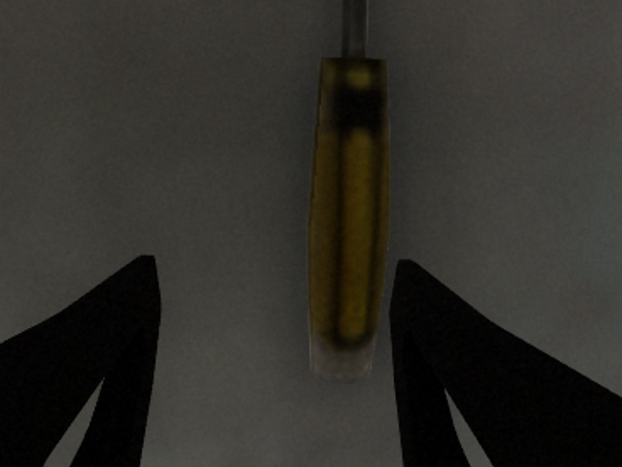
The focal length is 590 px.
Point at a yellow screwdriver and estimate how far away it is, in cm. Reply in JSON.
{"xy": [350, 163], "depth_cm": 13.6}
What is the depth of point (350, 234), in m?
0.139
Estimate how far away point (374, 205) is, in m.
0.139
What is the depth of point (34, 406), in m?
0.059
